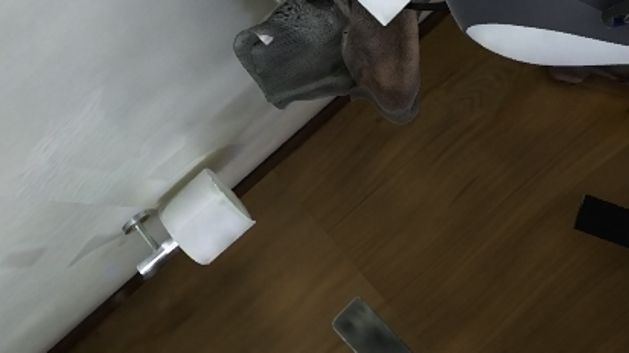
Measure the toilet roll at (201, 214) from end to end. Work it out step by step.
Actual span: about 11.8 cm
Endpoints: (180, 190), (229, 245)
Span in pixels = sqrt((229 - 180)^2 + (245 - 190)^2) = 74 px
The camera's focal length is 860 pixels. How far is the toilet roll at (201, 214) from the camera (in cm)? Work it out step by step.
Distance = focal length * actual span / span in pixels = 860 * 11.8 / 74 = 137.1 cm
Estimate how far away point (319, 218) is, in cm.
179.0
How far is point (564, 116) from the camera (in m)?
1.715
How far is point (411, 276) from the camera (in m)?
1.725
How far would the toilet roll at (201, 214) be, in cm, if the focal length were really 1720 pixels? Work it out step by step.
Distance = focal length * actual span / span in pixels = 1720 * 11.8 / 74 = 274.3 cm
